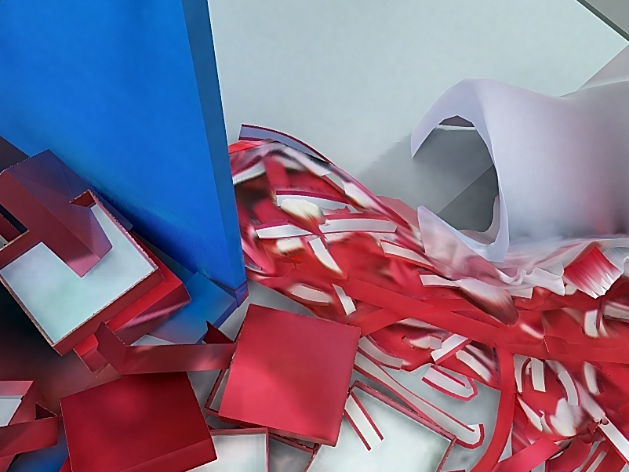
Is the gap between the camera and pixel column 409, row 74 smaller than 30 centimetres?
No.
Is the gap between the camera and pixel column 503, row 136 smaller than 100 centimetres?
Yes.
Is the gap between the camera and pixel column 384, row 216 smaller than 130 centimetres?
Yes.
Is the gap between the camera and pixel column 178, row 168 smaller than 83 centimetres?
Yes.
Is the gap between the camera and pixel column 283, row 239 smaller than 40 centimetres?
No.
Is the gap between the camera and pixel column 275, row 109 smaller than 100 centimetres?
Yes.
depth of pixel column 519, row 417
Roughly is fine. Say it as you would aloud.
Fifty-nine centimetres.
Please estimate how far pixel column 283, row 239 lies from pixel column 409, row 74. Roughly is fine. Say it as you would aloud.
Twenty-two centimetres.
